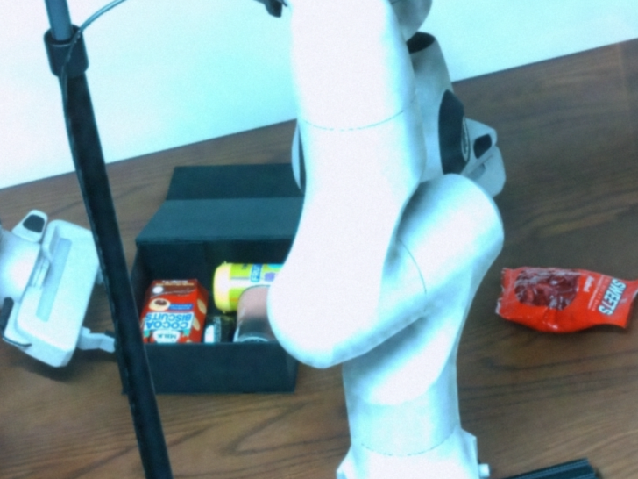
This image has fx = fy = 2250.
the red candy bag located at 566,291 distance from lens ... 8.5 ft
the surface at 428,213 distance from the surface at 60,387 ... 2.2 ft
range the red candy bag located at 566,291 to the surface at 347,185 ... 2.1 ft
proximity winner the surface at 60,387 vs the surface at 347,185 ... the surface at 347,185
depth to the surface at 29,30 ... 9.4 ft
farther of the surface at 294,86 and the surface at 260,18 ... the surface at 260,18
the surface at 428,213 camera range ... 6.9 ft
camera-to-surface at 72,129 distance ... 6.3 ft
